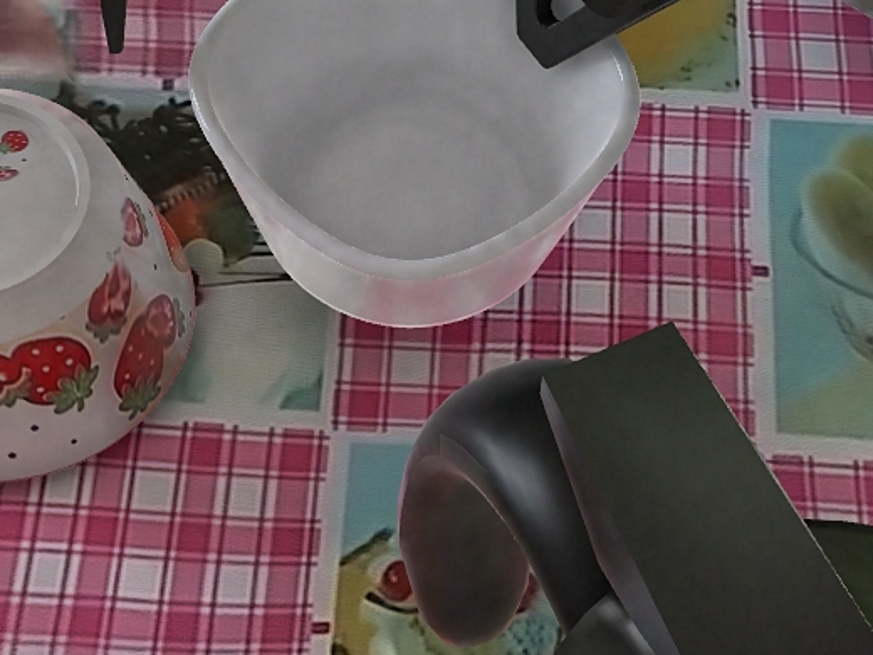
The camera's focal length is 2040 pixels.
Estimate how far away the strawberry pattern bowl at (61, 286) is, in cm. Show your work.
True span ≈ 11.0 cm
Opposite edges: (1, 89), (1, 482)
Apparent span = 482 - 89 = 393 px
Distance = focal length · true span / apparent span = 2040 · 11.0 / 393 = 57.1 cm
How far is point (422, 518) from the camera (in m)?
0.372
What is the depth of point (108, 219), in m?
0.557
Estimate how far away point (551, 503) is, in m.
0.306
